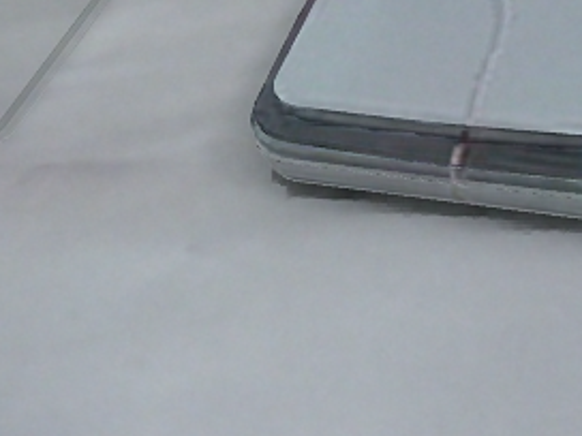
[INFO] point-to-point distance the surface at x=217, y=169–the surface at x=232, y=377: 7.1 centimetres
[INFO] point-to-point distance the surface at x=386, y=131–the surface at x=493, y=251: 4.3 centimetres
[INFO] point-to-point distance the surface at x=300, y=103–the surface at x=283, y=110: 1.0 centimetres
[INFO] the surface at x=217, y=169 depth estimate: 21.6 centimetres
[INFO] the surface at x=283, y=110 depth: 19.6 centimetres
[INFO] range to the surface at x=232, y=377: 17.0 centimetres
[INFO] the surface at x=386, y=131 vs the surface at x=523, y=353 farther: the surface at x=386, y=131
[INFO] estimated depth of the surface at x=493, y=251: 17.8 centimetres
